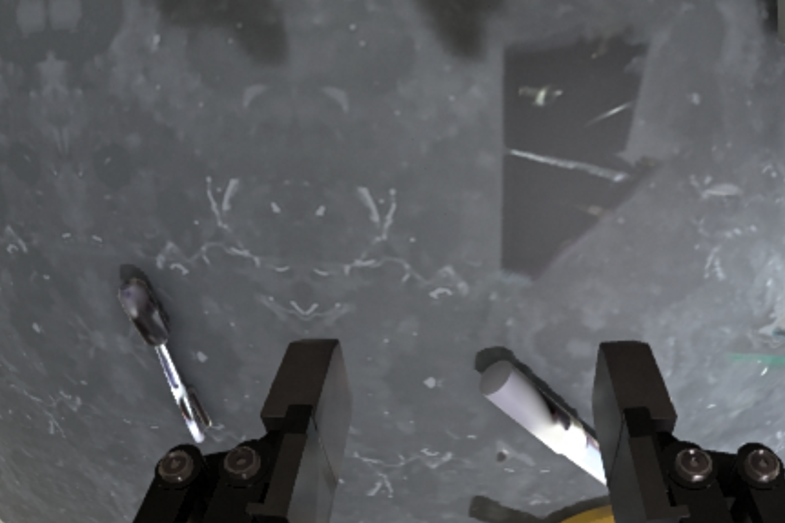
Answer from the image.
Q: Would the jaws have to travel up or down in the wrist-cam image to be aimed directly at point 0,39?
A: Up.
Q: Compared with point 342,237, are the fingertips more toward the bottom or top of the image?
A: Bottom.
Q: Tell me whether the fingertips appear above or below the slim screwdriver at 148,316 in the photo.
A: Below.
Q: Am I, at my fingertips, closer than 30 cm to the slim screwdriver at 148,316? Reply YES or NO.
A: YES.
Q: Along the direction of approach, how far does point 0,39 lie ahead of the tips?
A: 9.0 cm.
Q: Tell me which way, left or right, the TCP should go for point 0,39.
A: Left.
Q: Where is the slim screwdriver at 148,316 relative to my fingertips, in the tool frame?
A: 12.1 cm left; 4.9 cm down; 7.6 cm forward.
